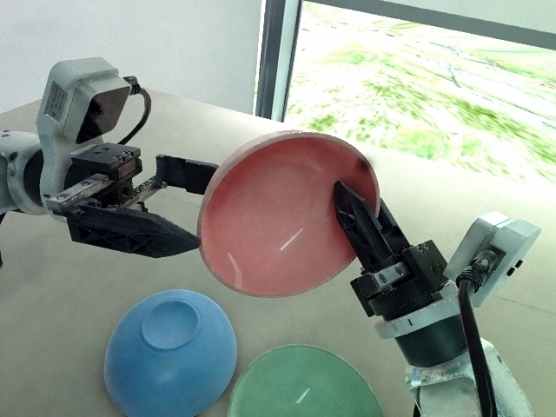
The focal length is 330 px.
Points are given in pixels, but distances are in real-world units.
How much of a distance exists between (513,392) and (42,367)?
39.5 cm

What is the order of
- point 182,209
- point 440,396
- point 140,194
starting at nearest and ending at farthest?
1. point 440,396
2. point 140,194
3. point 182,209

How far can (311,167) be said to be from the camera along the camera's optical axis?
26.9 centimetres

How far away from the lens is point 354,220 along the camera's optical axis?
24.5 cm

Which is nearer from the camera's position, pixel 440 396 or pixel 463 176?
pixel 440 396

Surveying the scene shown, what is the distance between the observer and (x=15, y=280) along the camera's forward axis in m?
0.395

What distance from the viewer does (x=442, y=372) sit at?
0.202 metres

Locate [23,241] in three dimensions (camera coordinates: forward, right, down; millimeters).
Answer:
(443, -339, 43)

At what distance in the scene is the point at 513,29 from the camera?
76.2cm

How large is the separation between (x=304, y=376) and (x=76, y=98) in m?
0.306

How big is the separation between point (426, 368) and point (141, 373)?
0.759ft

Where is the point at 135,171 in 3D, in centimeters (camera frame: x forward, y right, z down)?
(25.2, -10.9, -2.8)

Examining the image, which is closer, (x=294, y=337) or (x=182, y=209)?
(x=294, y=337)

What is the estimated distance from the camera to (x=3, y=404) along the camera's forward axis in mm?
297

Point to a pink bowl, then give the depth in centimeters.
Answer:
(257, 222), 28.3 centimeters

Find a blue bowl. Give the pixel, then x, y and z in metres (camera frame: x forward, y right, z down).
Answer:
(165, 353), at (0.297, -0.101, 0.129)

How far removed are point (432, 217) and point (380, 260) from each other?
0.441m

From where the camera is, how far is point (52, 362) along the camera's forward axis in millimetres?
330

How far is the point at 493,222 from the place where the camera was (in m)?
0.185
